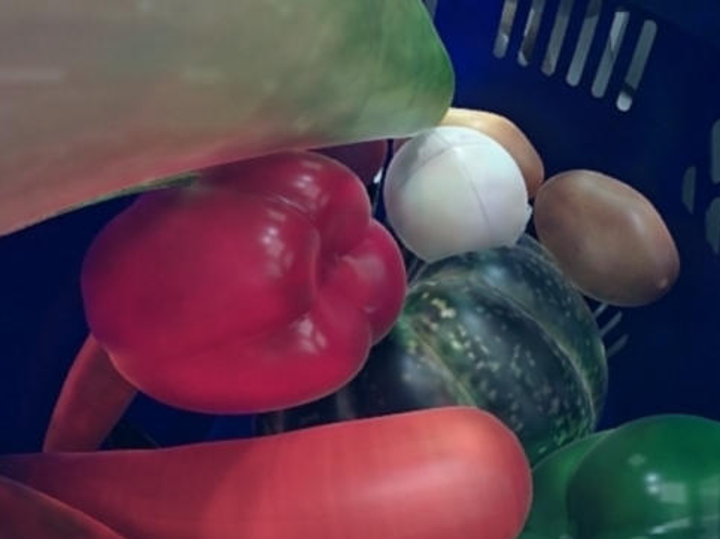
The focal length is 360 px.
**Tell me the distance from the viewpoint to pixel [497, 154]. (Unit: cm)**
around 12.0 centimetres

**Tell me the distance from the viewpoint to the brown potato near [610, 267]. (Unit: cm)**
around 11.8 centimetres

**Tell me the distance from the viewpoint to the round white vegetable near [434, 188]. (Unit: cm)**
around 11.8 centimetres

**Tell me the distance from the viewpoint to the red pepper near [276, 329]. (Unit: cm)**
around 6.9 centimetres

**Tell me the distance from the viewpoint to pixel [467, 250]. (Unit: cm)**
around 12.2 centimetres

